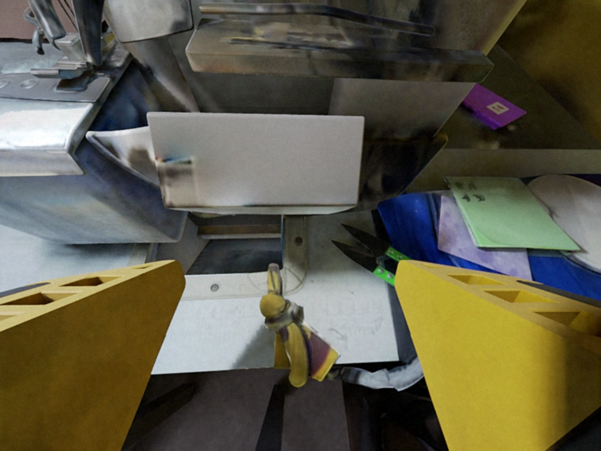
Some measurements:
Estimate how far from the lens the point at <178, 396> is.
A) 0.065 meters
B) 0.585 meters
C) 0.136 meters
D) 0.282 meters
B
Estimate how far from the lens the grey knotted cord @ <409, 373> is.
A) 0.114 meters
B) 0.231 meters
A
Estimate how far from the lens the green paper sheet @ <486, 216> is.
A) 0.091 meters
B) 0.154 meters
B
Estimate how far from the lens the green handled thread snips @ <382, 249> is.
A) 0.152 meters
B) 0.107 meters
A
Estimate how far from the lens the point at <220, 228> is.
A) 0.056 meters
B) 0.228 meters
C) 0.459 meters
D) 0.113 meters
B
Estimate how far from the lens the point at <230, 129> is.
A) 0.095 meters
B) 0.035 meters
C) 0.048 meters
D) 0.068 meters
D
